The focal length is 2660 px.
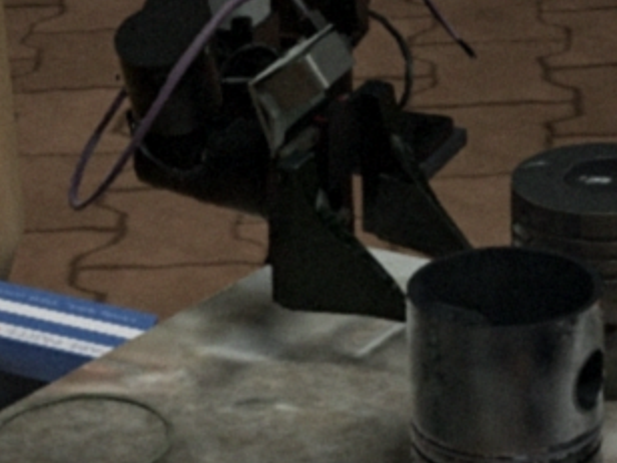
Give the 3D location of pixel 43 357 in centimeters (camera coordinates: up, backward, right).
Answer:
(-11.2, -235.1, -23.6)

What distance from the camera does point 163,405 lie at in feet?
5.206

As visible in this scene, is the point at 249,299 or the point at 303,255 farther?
the point at 249,299

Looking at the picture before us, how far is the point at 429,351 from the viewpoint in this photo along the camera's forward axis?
142.2cm

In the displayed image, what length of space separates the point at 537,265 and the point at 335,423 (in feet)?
0.531

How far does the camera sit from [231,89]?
1.680m

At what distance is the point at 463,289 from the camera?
4.894ft

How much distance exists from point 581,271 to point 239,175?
0.260 m

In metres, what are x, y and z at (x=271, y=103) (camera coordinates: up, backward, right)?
(0.076, -1.582, -0.022)

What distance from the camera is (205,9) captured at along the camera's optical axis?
1634mm

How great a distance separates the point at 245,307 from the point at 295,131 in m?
0.155

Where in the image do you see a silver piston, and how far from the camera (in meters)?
(473, 453), 1.429 meters

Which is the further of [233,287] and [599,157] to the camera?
[233,287]

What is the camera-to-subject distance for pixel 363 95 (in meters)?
1.634

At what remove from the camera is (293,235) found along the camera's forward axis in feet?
5.191

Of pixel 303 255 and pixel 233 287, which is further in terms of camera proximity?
pixel 233 287

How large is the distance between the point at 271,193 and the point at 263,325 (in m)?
0.110

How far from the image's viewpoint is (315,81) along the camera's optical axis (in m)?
1.556
